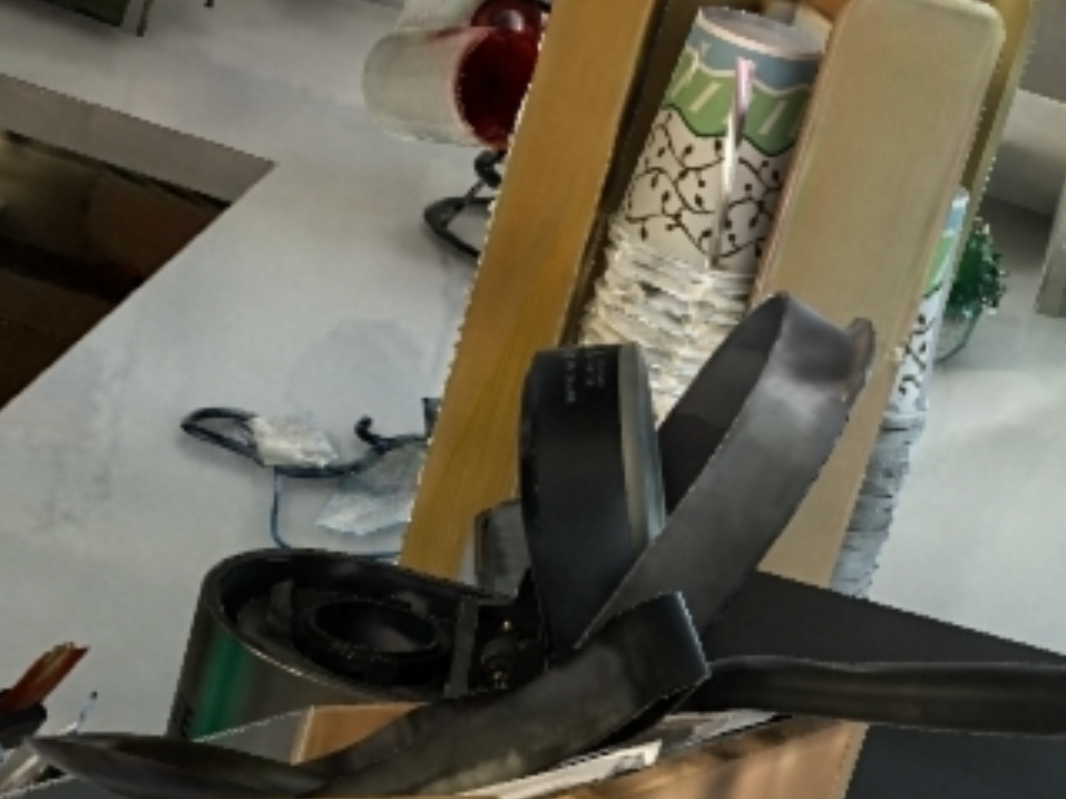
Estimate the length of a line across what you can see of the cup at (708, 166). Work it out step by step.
Actual span ≈ 13.1 cm
Edges: (676, 263), (758, 17)
Span in the image = sqrt((758 - 676)^2 + (263 - 17)^2) = 259 px
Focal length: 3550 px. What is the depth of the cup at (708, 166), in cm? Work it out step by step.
Distance from the camera = focal length * actual span / span in the image = 3550 * 13.1 / 259 = 179.6 cm
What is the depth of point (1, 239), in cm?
281.7
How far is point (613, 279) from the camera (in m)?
1.704
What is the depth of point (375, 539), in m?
2.108
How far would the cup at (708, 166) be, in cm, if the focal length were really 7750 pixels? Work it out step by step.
Distance from the camera = focal length * actual span / span in the image = 7750 * 13.1 / 259 = 392.0 cm
